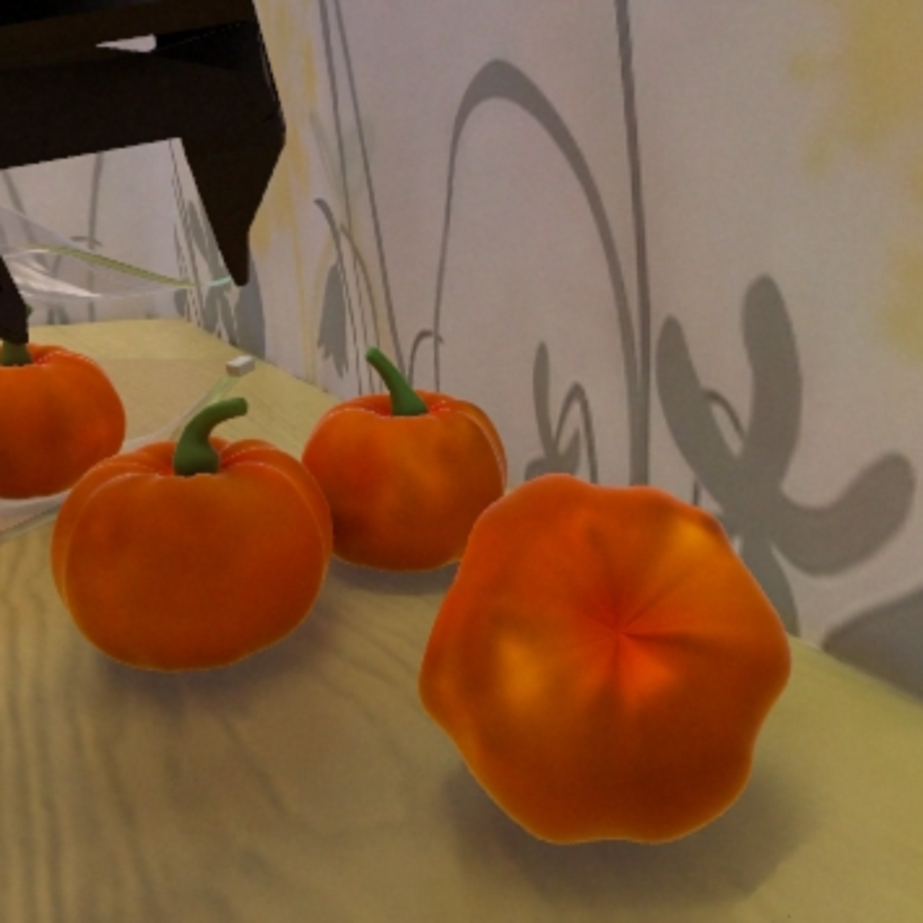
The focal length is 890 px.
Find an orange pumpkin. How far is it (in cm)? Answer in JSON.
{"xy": [219, 542], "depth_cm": 24.9}
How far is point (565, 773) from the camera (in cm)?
17.7
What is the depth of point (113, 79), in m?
0.162
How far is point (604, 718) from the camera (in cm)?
17.7
